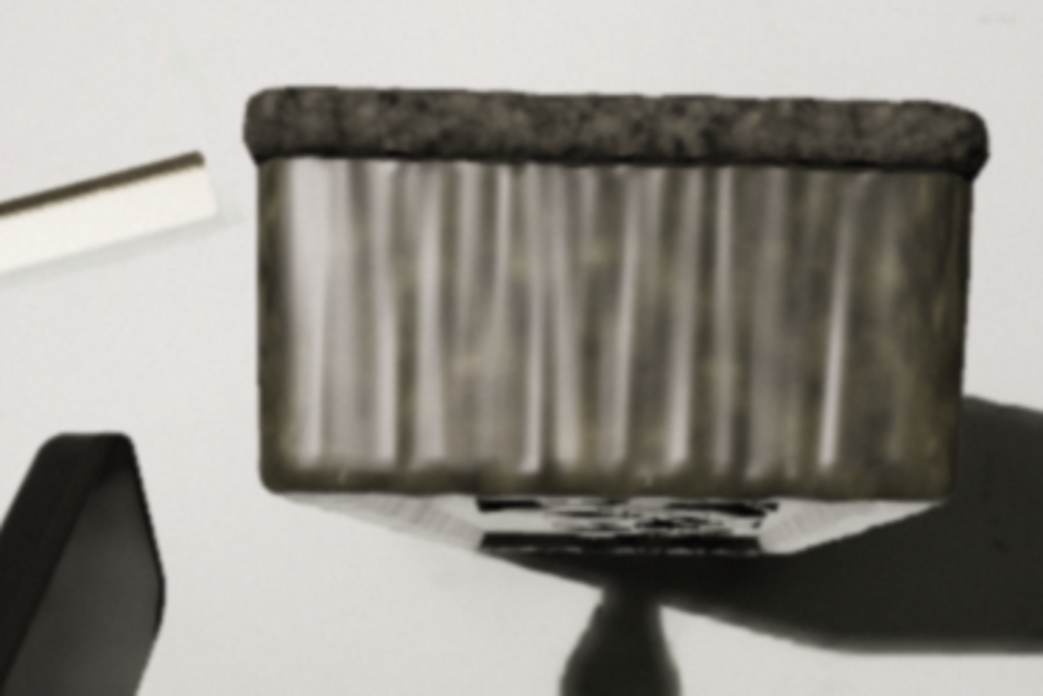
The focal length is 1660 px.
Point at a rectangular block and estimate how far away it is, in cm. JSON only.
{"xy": [465, 336], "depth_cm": 11.4}
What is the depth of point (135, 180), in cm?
25.0
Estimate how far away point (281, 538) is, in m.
0.233
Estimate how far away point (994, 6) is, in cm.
25.7
